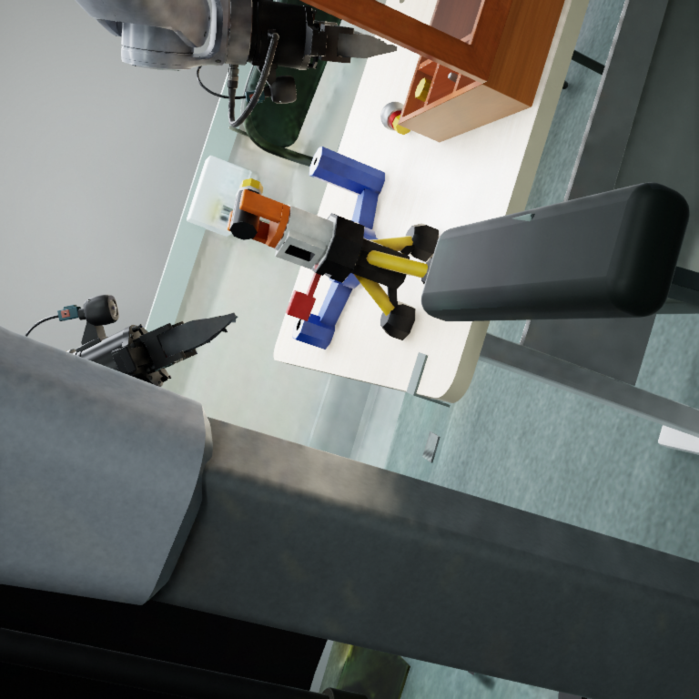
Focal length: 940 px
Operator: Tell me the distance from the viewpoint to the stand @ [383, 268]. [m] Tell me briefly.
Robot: Around 0.869 metres.
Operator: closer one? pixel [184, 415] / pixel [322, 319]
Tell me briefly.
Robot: Pixel [184, 415] is closer to the camera.
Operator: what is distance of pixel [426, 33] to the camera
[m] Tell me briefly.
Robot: It's roughly 0.767 metres from the lens.
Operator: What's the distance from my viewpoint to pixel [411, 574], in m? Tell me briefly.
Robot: 0.732 metres or so.
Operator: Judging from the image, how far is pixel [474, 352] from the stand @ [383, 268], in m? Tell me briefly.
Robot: Somewhere around 0.132 metres.
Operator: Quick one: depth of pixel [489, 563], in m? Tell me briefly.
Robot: Looks like 0.744 metres.
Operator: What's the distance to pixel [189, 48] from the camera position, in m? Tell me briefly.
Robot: Approximately 1.004 metres.
